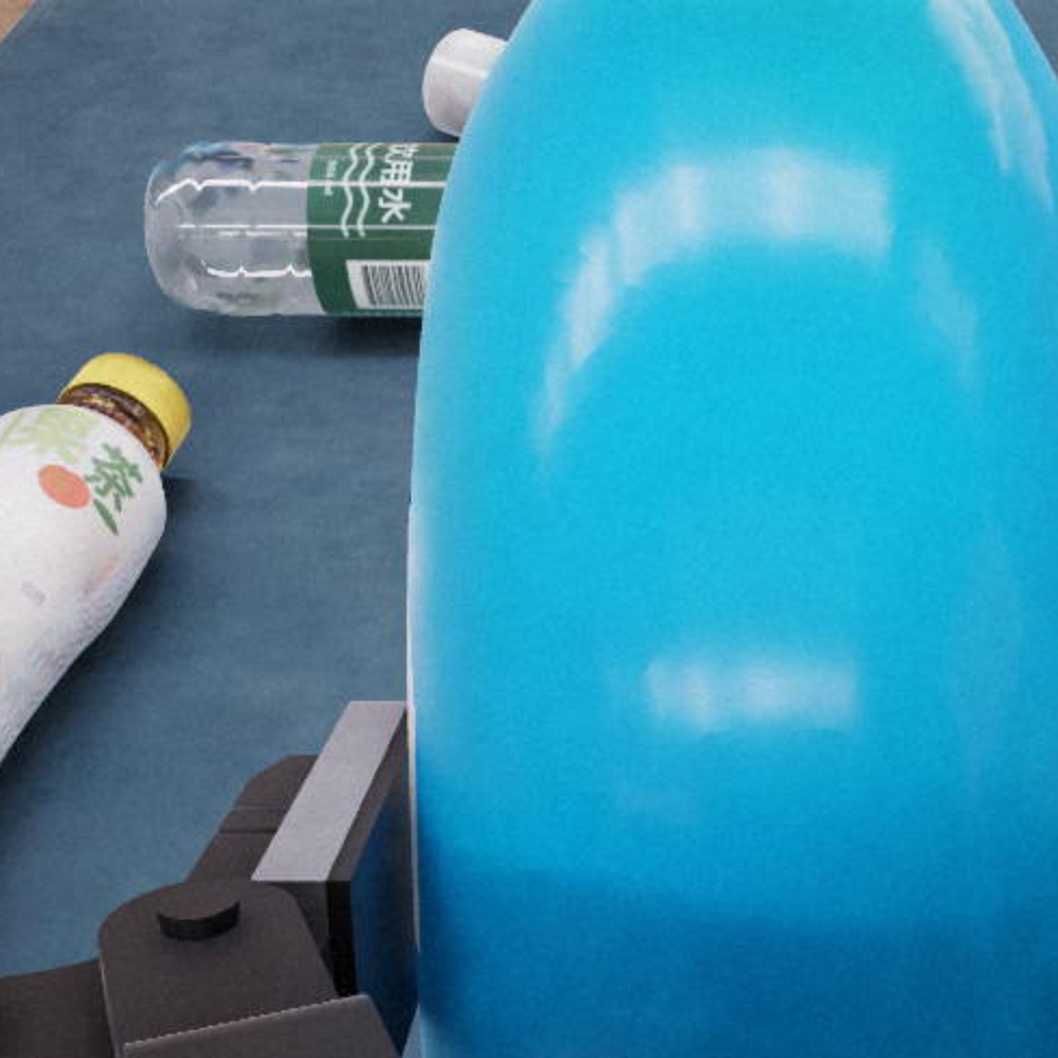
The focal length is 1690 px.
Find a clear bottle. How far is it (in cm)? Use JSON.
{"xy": [336, 197], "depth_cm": 61.9}
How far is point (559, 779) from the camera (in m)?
0.112
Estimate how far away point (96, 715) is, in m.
0.515
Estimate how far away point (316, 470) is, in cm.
59.8
